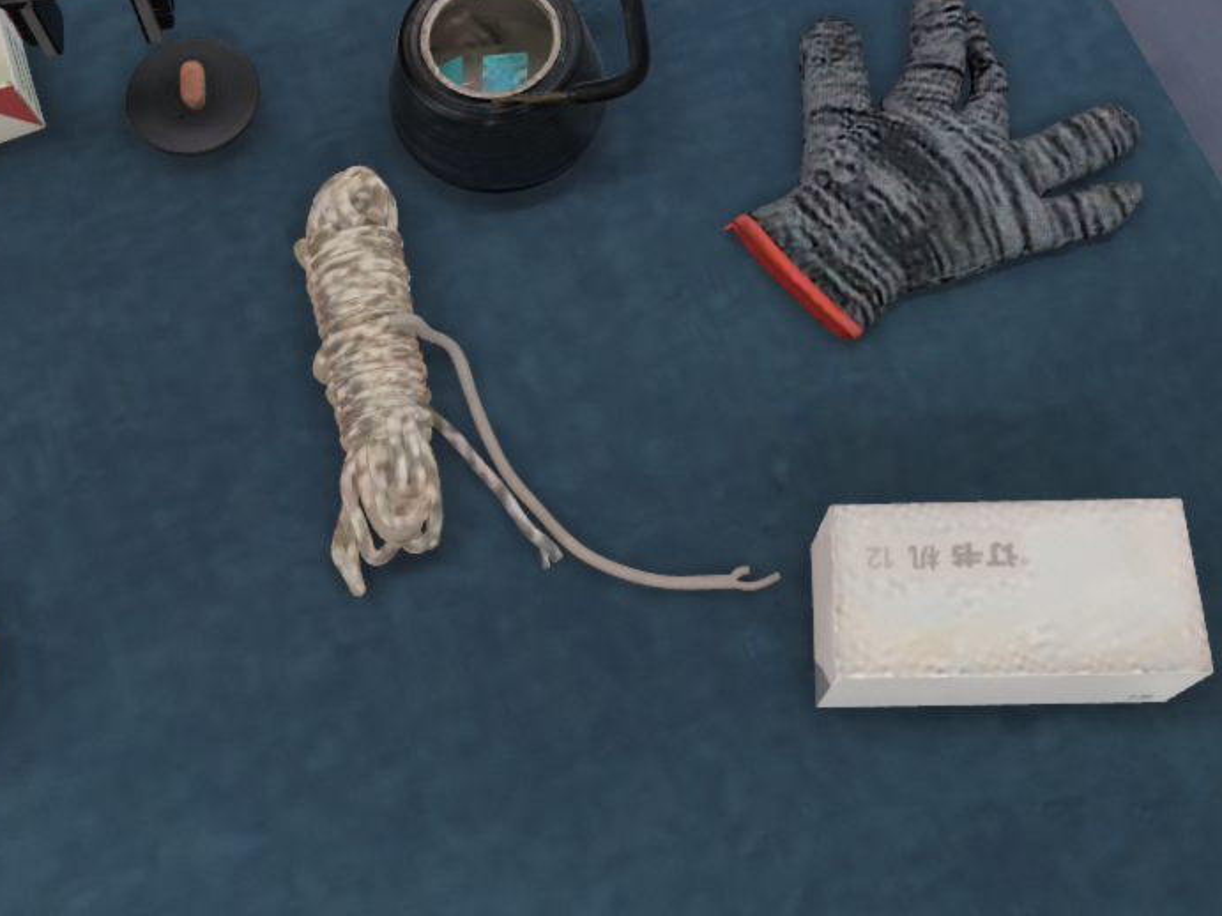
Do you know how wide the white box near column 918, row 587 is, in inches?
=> 3.1
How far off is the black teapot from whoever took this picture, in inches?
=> 30.8
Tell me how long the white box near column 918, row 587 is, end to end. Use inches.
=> 5.3
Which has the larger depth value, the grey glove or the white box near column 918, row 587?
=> grey glove
